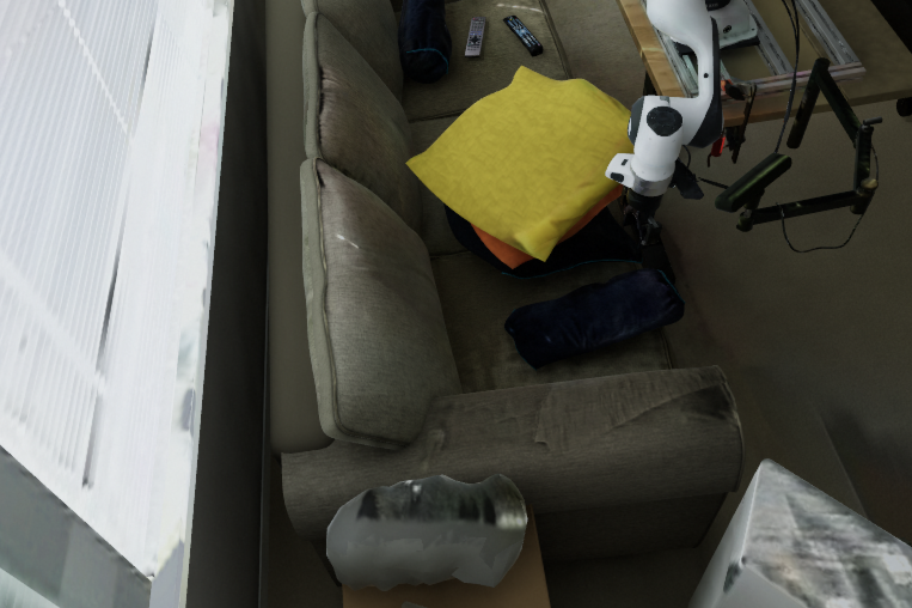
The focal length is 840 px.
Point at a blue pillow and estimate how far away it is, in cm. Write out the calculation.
Pixel: (587, 332)
Endpoints: (515, 343), (676, 288)
Size in the image = sqrt((676 - 515)^2 + (343 - 288)^2) = 170 px
Physical size: about 39.6 cm
Distance = focal length * physical size / size in the image = 840 * 39.6 / 170 = 195.7 cm
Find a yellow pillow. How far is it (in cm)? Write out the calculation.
Pixel: (510, 189)
Endpoints: (467, 220), (596, 87)
Size in the image = sqrt((596 - 467)^2 + (220 - 87)^2) = 185 px
Physical size: about 44.0 cm
Distance = focal length * physical size / size in the image = 840 * 44.0 / 185 = 199.8 cm
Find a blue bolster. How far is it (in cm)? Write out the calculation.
Pixel: (423, 19)
Endpoints: (398, 28), (448, 28)
Size in the image = 448 - 398 = 50 px
Physical size: about 17.6 cm
Distance = focal length * physical size / size in the image = 840 * 17.6 / 50 = 295.7 cm
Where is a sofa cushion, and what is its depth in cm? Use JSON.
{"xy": [384, 399], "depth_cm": 164.4}
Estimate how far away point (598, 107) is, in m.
1.981
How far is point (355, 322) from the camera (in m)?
1.715
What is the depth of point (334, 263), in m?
1.817
